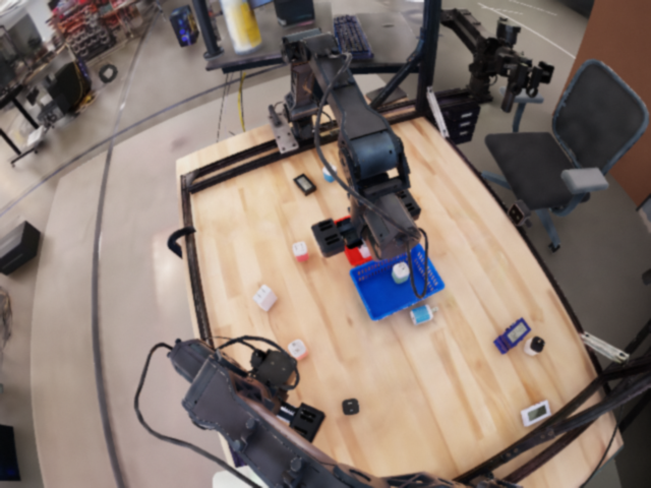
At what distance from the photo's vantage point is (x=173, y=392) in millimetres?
1350

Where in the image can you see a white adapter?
(262, 299)

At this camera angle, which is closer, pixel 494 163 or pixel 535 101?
pixel 535 101

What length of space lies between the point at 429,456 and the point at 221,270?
1.890 feet

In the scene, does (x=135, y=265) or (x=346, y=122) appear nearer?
(x=346, y=122)

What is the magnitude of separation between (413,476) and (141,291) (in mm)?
1913

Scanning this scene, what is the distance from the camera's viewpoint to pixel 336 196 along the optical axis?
0.739 metres

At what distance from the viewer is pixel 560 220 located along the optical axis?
1590 mm

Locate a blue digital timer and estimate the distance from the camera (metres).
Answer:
[517, 327], 0.494 metres

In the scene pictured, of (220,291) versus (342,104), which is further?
(220,291)

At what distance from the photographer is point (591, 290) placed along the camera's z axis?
4.409ft

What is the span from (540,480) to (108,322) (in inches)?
84.50

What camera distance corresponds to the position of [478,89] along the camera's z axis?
33.11 inches

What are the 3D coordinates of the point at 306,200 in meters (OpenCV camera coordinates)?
(-0.045, -0.104, 0.743)

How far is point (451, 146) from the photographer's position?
0.788 metres

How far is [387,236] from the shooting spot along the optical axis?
37.7 centimetres

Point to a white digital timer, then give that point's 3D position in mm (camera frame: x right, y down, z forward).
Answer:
(539, 409), at (409, 316, 436)

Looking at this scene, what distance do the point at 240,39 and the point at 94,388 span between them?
198.3cm

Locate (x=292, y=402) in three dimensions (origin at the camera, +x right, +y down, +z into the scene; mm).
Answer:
(-61, 292, 522)

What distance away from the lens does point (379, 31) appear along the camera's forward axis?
3.480 ft
